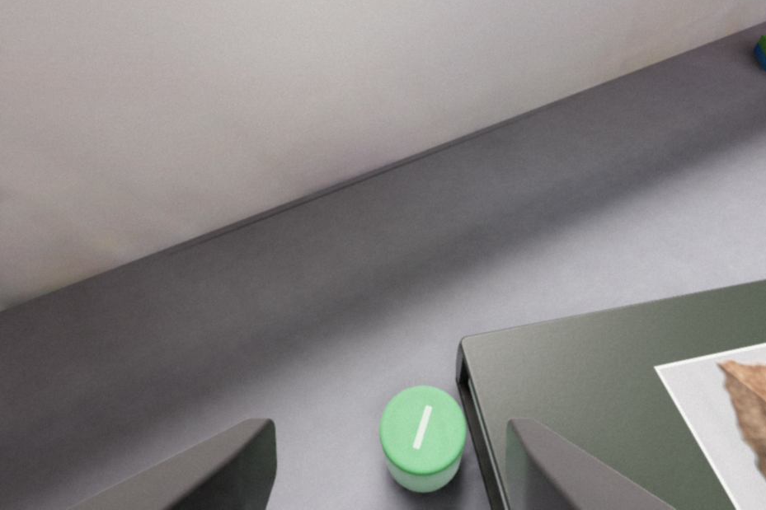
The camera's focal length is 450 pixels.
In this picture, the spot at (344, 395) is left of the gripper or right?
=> left
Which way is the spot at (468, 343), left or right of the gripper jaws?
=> right
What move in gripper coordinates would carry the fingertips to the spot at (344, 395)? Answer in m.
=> left 0.026 meters, then down 0.041 meters, then forward 0.101 meters
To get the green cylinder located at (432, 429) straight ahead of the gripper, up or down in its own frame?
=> down
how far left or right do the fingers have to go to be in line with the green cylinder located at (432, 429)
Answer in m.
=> right 0.009 meters
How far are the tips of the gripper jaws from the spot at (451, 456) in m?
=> 0.073 meters
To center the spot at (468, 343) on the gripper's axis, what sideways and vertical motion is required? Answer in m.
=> right 0.022 meters, then down 0.012 meters
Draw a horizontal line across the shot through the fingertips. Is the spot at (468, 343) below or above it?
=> above
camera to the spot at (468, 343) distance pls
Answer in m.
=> 0.157 meters
